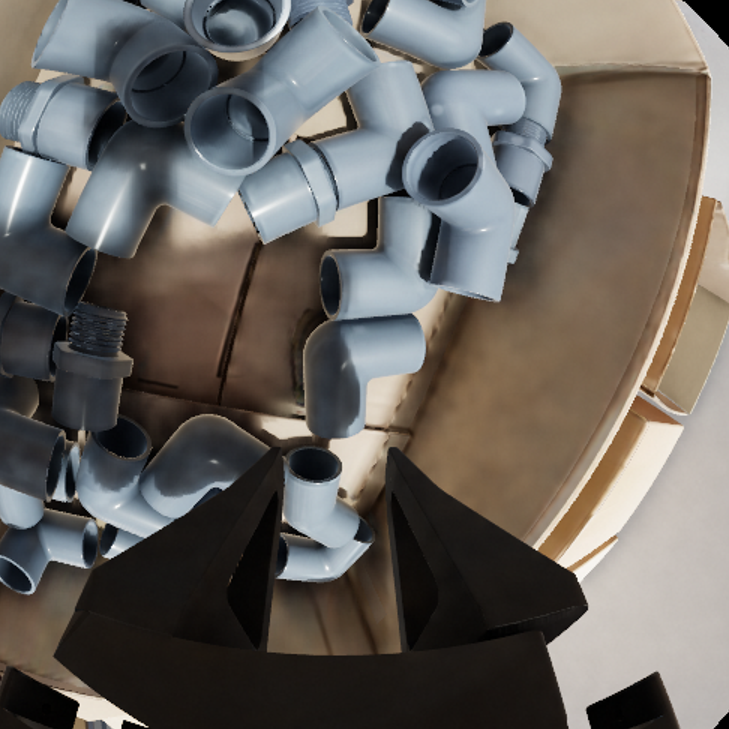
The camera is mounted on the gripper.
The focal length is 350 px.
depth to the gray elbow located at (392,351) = 0.132 meters
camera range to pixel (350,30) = 0.073 meters
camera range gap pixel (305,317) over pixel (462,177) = 0.031 meters
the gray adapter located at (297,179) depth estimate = 0.093 meters
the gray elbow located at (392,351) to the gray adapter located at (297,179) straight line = 0.070 meters
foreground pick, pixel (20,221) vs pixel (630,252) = Pixel (20,221)
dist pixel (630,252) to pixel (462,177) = 0.067 meters
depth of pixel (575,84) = 0.117 meters
